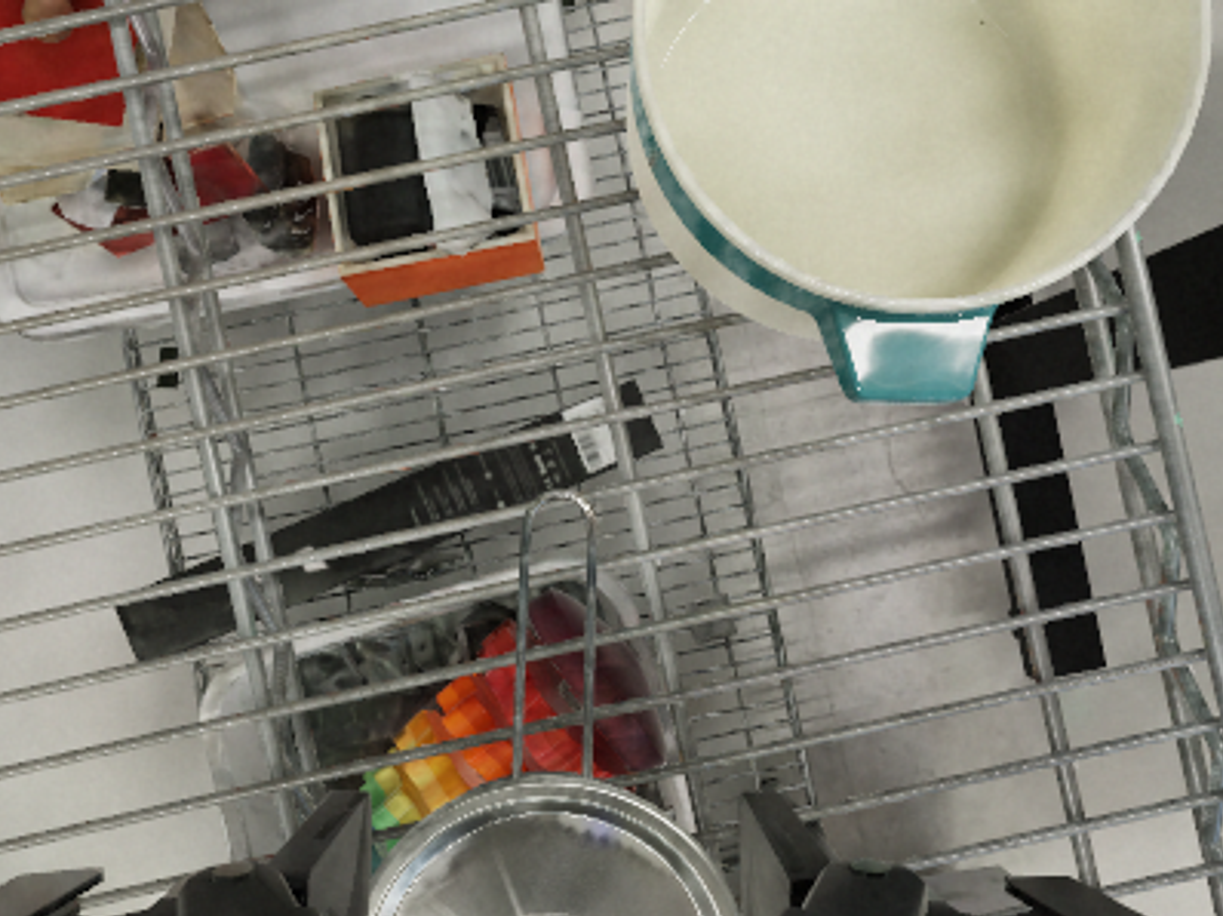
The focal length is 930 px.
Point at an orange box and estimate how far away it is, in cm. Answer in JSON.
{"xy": [511, 262], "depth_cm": 63.2}
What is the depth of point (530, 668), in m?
0.631
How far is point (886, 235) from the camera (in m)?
0.256
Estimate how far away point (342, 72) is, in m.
0.673
